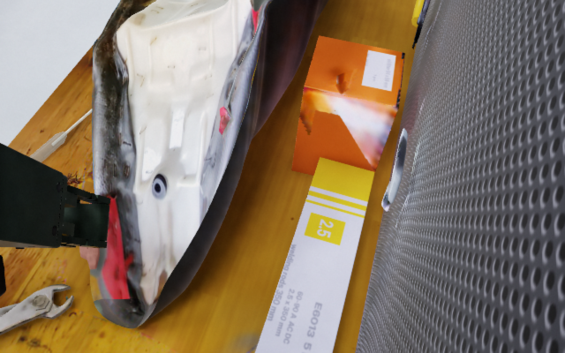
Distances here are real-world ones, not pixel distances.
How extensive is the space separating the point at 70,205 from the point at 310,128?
28.8 cm

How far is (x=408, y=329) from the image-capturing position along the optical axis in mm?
264

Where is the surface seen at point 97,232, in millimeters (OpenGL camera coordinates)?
(-120, -36, -326)

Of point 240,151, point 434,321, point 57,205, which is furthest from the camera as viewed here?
point 240,151

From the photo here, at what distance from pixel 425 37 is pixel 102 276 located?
46.1 centimetres

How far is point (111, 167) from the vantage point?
19.03 inches

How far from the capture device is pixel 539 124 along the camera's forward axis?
156 mm

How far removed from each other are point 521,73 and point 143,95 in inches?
15.09

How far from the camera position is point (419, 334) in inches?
9.30

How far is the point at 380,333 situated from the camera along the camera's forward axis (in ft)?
1.142

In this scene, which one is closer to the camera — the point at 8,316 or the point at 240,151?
the point at 240,151

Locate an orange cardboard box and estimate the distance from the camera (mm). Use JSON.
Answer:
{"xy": [360, 129], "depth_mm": 509}

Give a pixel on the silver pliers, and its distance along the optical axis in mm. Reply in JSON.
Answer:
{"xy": [41, 297], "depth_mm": 459}

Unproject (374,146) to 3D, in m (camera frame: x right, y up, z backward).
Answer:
(0.096, 0.031, -0.524)

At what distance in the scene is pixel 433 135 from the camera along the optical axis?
1.164ft

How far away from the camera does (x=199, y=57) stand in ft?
1.520

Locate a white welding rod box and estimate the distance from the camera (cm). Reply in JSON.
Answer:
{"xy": [317, 321], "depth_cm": 44.0}

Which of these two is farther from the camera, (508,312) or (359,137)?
(359,137)

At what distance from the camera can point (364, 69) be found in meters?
0.506

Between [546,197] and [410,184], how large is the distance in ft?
0.893
